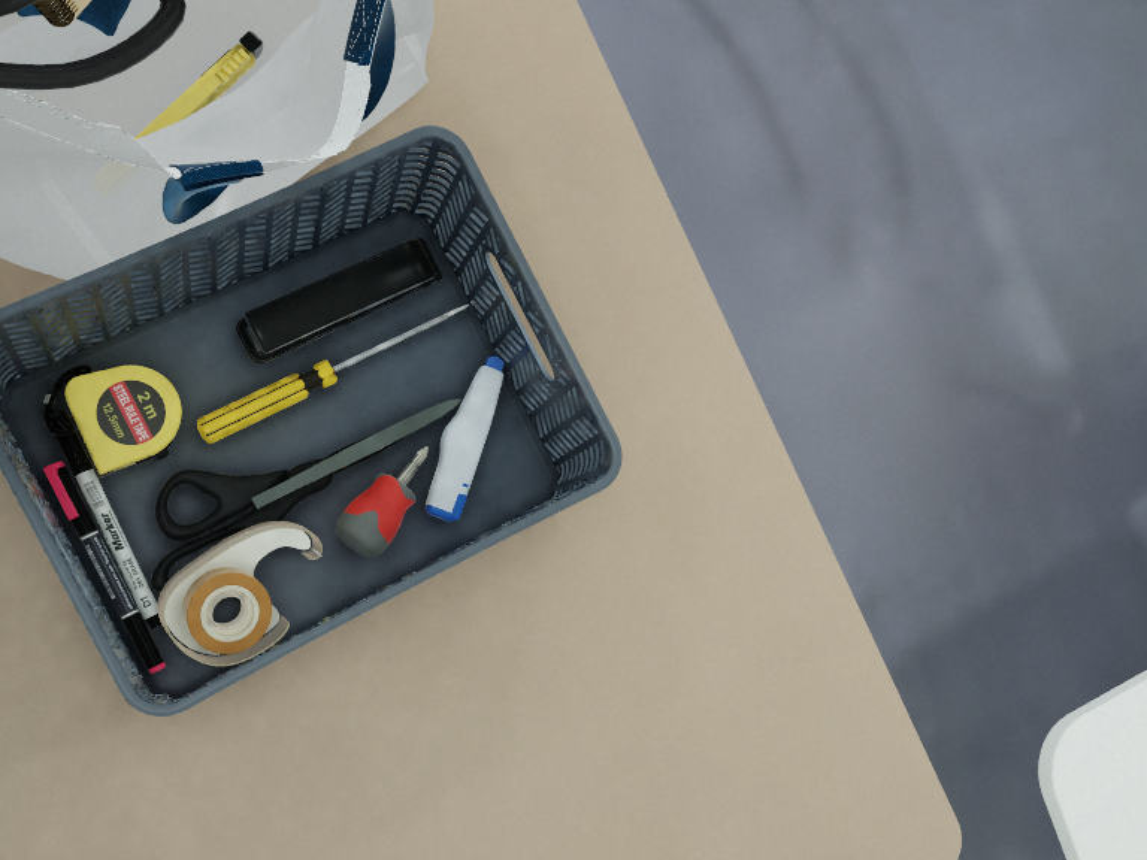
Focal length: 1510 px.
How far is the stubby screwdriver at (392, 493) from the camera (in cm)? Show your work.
Actual span ≈ 7.8 cm
Edge pixels: (350, 547), (428, 450)
Span in pixels = √((428 - 350)² + (547 - 450)²) = 124 px
Distance from the camera = focal length × actual span / span in pixels = 1510 × 7.8 / 124 = 95.0 cm
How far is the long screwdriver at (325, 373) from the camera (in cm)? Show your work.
Actual span ≈ 18.3 cm
Edge pixels: (200, 433), (470, 305)
Span in pixels = √((470 - 200)² + (433 - 305)²) = 299 px
Distance from the camera = focal length × actual span / span in pixels = 1510 × 18.3 / 299 = 92.4 cm
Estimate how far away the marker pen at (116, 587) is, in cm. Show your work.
Actual span ≈ 13.3 cm
Edge pixels: (52, 464), (159, 670)
Span in pixels = √((159 - 52)² + (670 - 464)²) = 232 px
Distance from the camera = focal length × actual span / span in pixels = 1510 × 13.3 / 232 = 86.6 cm
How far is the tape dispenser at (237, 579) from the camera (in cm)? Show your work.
Actual span ≈ 6.8 cm
Edge pixels: (215, 545), (279, 640)
Span in pixels = √((279 - 215)² + (640 - 545)²) = 115 px
Distance from the camera = focal length × actual span / span in pixels = 1510 × 6.8 / 115 = 89.3 cm
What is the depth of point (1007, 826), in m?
2.043
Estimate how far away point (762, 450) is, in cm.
103.0
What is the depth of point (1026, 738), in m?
2.069
